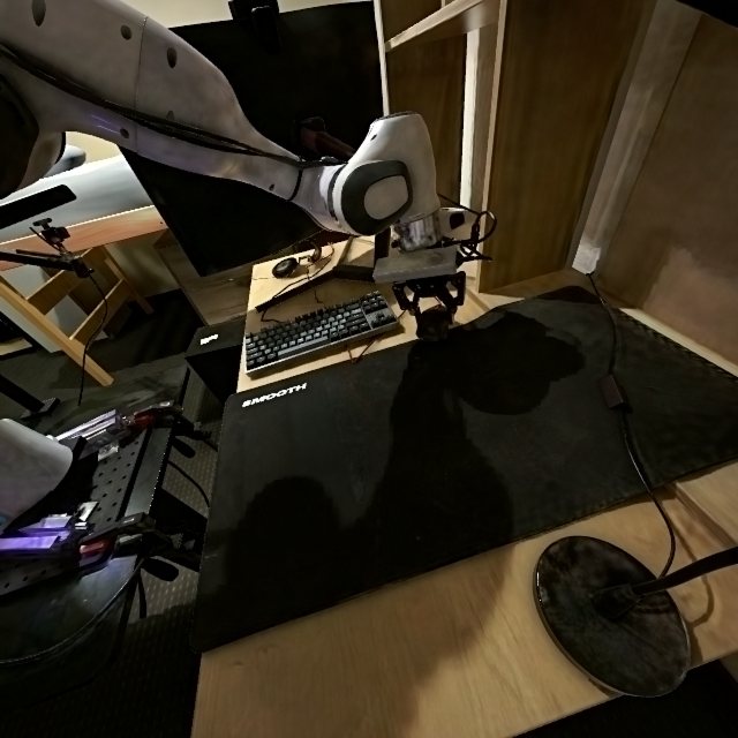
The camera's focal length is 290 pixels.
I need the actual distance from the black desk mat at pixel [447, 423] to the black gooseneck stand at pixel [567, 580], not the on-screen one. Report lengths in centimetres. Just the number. 22.9
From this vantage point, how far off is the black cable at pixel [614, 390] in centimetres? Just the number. 42.7
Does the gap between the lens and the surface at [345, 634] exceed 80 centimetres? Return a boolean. false
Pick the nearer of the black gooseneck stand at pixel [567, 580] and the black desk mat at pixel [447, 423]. black gooseneck stand
